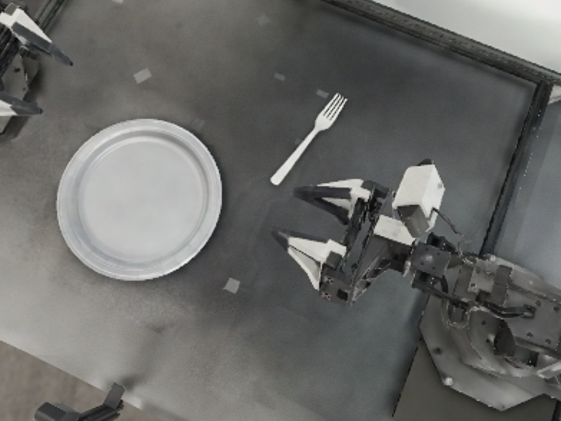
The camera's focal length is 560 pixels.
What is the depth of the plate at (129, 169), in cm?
89.5
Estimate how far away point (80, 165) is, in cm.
91.2
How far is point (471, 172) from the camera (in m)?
0.914
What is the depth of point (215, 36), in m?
0.994
